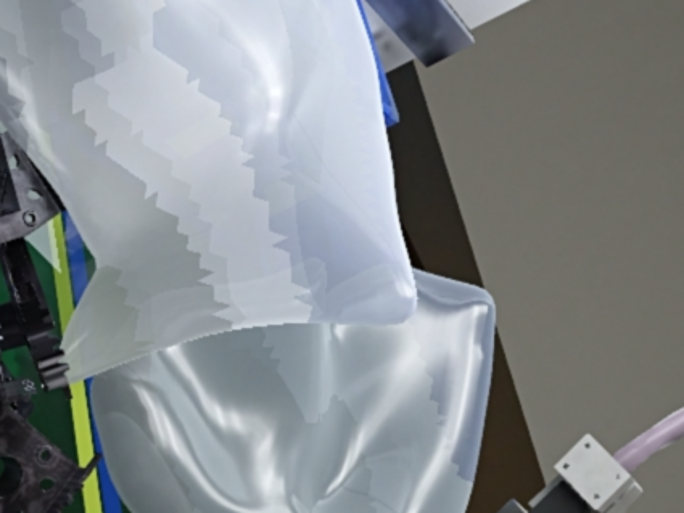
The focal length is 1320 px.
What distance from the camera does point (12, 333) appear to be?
0.477 metres

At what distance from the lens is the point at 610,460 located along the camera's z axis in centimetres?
39.5

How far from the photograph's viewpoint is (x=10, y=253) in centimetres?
50.0

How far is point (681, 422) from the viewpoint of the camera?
0.418 metres

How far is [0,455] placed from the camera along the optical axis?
0.438 metres

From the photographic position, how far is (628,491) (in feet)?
1.302

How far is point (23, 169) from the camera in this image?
51.5cm

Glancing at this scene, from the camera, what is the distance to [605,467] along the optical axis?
0.395 metres
